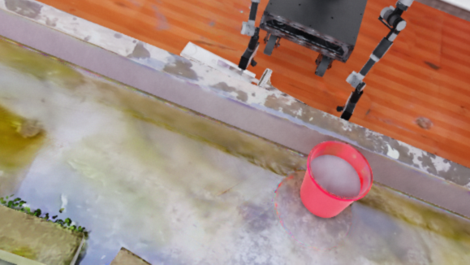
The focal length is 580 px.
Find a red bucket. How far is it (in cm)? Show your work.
Position in the image: (324, 180)
Endpoints: (300, 197), (363, 155)
Span in the image = sqrt((363 - 300)^2 + (197 - 155)^2) = 76 px
Real span: about 35.3 cm
Distance from the camera = focal length * real span / span in the image = 580 * 35.3 / 76 = 269.4 cm
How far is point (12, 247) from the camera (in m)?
2.237
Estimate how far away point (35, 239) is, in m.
2.277
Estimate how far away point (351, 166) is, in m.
2.765
